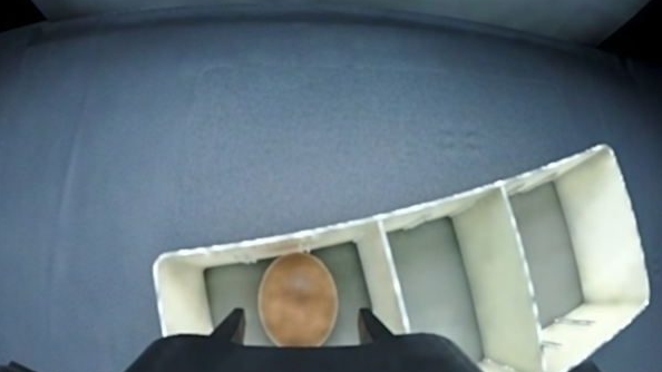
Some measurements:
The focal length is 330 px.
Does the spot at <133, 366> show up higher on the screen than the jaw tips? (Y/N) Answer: N.
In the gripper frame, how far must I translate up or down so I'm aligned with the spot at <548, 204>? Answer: Up by 0.5 inches.
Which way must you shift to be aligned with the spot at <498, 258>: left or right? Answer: Right.
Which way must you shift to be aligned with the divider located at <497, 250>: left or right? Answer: Right.
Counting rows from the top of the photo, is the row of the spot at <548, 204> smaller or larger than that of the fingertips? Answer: Smaller.
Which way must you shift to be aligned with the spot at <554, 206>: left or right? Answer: Right.
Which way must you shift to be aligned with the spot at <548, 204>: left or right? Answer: Right.
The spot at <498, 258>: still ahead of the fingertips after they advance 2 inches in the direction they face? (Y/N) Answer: N.
